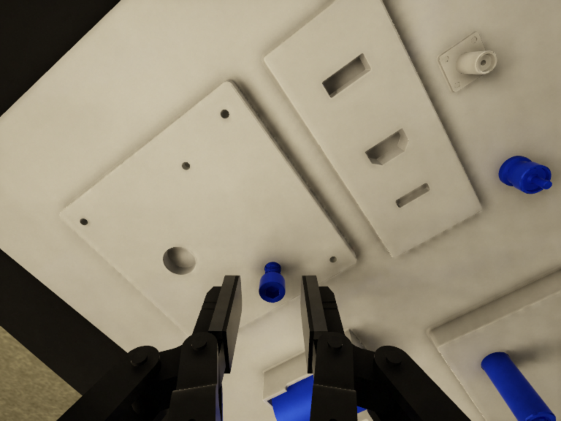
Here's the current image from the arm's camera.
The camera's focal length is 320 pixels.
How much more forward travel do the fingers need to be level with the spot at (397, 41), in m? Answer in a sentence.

The spot at (397, 41) is 0.025 m ahead.

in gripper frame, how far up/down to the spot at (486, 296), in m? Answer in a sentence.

The TCP, moving up or down in the gripper frame to center on the spot at (486, 296), needs to go 0.025 m down.

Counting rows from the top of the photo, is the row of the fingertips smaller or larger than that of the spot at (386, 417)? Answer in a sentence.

The row number is smaller for the fingertips.

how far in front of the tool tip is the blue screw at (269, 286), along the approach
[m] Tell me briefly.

The blue screw at (269, 286): 0.005 m.

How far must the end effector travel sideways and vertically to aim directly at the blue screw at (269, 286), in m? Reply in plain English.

0.001 m left and 0.004 m up in the gripper's own frame.

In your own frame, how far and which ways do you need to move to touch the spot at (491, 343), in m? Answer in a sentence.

You'd move 0.127 m right, 0.048 m down and 0.018 m forward.

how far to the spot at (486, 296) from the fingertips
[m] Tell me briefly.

Something like 0.132 m.

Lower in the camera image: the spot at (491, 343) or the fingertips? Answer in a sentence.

In the camera image, the spot at (491, 343) appears lower than the fingertips.

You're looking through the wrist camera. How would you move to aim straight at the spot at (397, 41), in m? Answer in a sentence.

It needs 0.051 m right and 0.108 m up.

